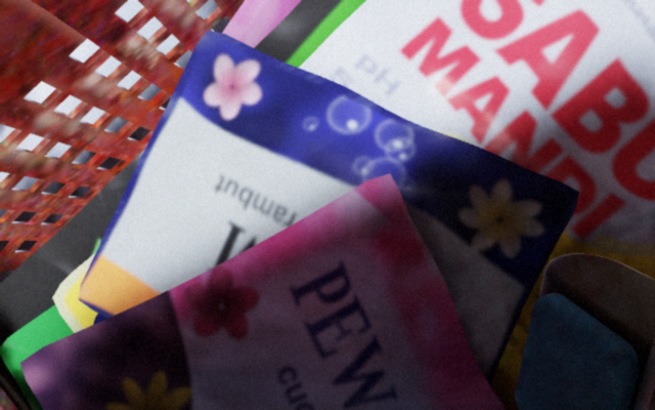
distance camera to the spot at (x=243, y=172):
145 mm
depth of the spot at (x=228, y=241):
145 mm
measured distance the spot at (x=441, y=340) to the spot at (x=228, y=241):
46 mm
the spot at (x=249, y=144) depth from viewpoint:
146 mm
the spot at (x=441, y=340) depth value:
134 mm
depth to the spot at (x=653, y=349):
93 mm
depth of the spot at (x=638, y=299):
105 mm
